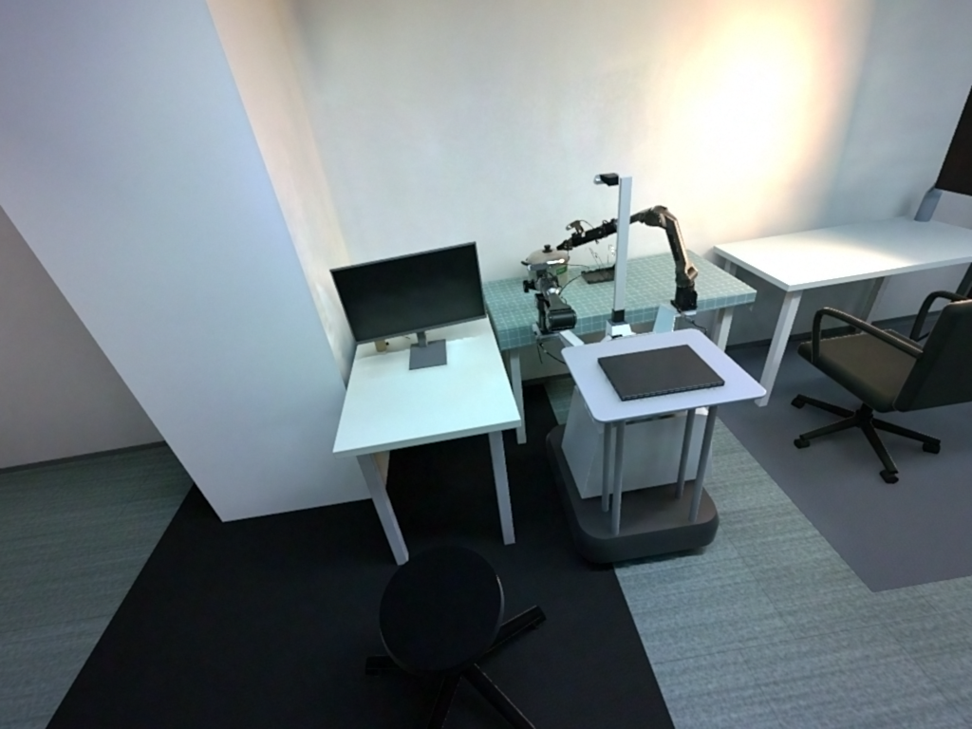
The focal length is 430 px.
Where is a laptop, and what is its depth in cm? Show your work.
Position in the image: (626, 380)
Endpoints: (608, 379), (708, 364)
Size in pixels = √((708 − 608)² + (379 − 364)²) = 101 px
Real size ≈ 32.6 cm
Distance from the camera = focal length × real size ÷ size in pixels = 430 × 32.6 ÷ 101 = 138.8 cm
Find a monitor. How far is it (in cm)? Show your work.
Position in the image: (439, 284)
Endpoints: (348, 324), (484, 298)
Size in pixels = √((484 − 348)² + (324 − 298)²) = 138 px
Real size ≈ 53.8 cm
Distance from the camera = focal length × real size ÷ size in pixels = 430 × 53.8 ÷ 138 = 167.6 cm
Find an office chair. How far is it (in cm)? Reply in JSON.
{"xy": [876, 355], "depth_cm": 192.3}
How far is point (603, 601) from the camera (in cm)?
159.6
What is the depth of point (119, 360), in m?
1.597
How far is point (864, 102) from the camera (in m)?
2.136
